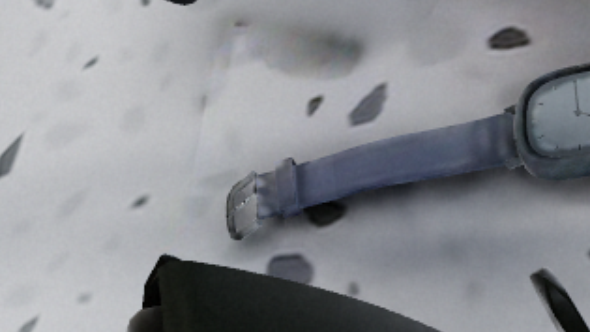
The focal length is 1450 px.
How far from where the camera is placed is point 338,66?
42.8 cm

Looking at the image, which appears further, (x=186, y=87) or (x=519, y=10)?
(x=186, y=87)

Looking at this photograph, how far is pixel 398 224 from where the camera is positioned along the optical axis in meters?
0.38

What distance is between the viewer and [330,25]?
0.44 m

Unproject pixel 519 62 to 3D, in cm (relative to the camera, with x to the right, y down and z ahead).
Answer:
(6.1, -2.8, 40.1)

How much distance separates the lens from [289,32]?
446 millimetres

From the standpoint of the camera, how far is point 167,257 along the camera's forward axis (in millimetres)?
118

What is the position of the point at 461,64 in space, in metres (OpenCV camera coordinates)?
(0.046, -0.028, 0.409)

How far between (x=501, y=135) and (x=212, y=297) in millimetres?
277

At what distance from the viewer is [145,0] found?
48.4 cm

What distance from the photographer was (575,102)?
37.5cm

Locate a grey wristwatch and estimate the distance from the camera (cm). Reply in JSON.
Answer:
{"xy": [555, 109], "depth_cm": 37.6}

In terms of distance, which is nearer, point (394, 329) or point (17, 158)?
point (394, 329)

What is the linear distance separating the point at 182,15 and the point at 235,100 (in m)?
0.05

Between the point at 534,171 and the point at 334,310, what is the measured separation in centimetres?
26.0

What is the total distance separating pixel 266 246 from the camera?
15.63 inches

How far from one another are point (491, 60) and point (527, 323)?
0.09 metres
